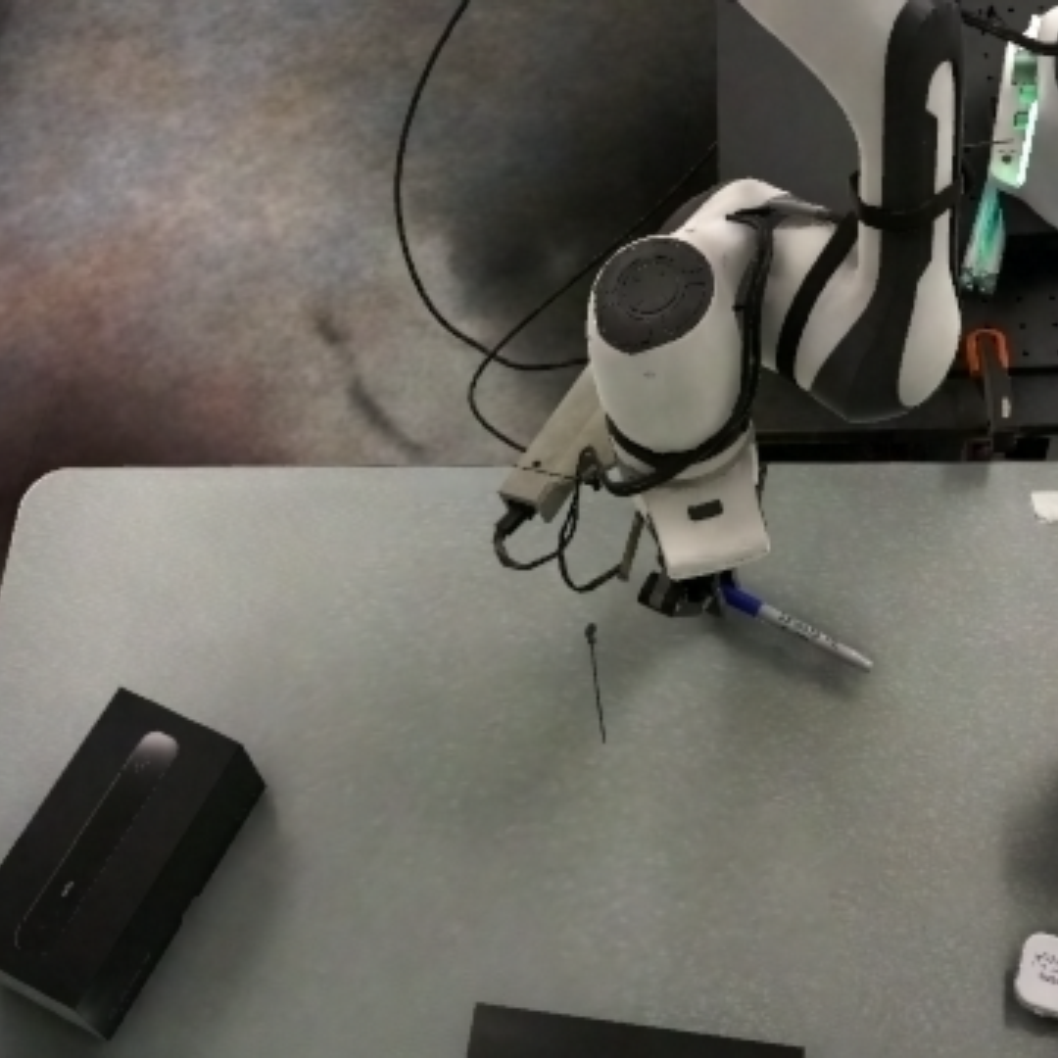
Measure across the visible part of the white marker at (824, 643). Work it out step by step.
True size ≈ 8.7 cm
Endpoints: (758, 610), (870, 666)
Size in the image = sqrt((870 - 758)^2 + (666 - 610)^2) = 125 px
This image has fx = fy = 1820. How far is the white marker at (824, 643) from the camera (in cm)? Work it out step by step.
Distance from the camera = focal length * true size / size in the image = 1820 * 8.7 / 125 = 126.7 cm
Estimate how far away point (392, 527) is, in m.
1.382
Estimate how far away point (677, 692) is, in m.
1.290
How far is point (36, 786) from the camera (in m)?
1.305
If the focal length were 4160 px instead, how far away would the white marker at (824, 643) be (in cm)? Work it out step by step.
Distance from the camera = focal length * true size / size in the image = 4160 * 8.7 / 125 = 289.5 cm
